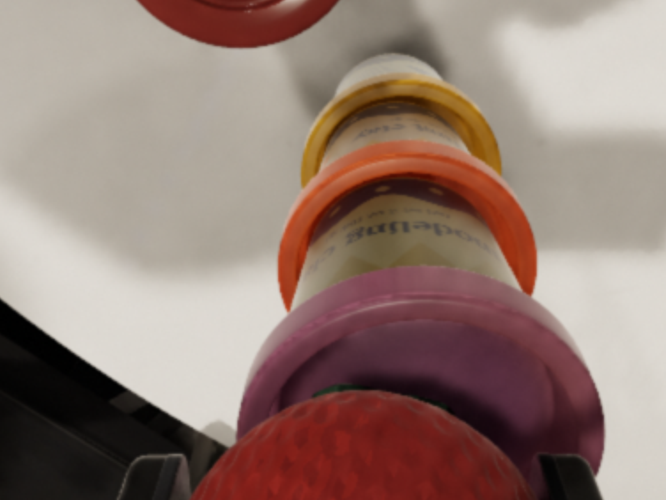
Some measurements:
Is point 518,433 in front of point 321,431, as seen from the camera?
no

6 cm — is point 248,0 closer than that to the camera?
no

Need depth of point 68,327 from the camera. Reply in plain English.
From where the picture was taken, point 68,327 is about 28.9 cm away.

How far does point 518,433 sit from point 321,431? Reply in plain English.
In the real scene, point 321,431 and point 518,433 are separated by 4.6 cm, point to point.

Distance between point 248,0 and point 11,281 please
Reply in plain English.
Measured in 3D, the distance from point 248,0 to point 11,281 is 18.7 cm.

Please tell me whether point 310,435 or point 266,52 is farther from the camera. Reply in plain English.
In this photo, of point 310,435 and point 266,52, the more distant one is point 266,52.

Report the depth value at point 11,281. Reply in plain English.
The z-distance from the camera to point 11,281 is 28.0 cm.

